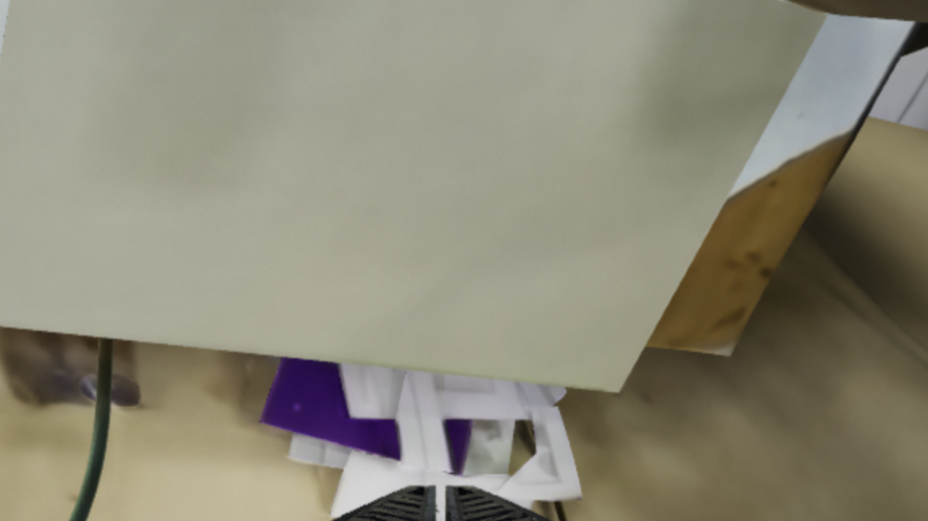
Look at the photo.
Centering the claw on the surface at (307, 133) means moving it 3 centimetres left and 6 centimetres up.
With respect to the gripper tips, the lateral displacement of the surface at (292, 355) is 4 centimetres left.
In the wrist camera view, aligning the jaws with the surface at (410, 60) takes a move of 1 centimetre left and 7 centimetres up.
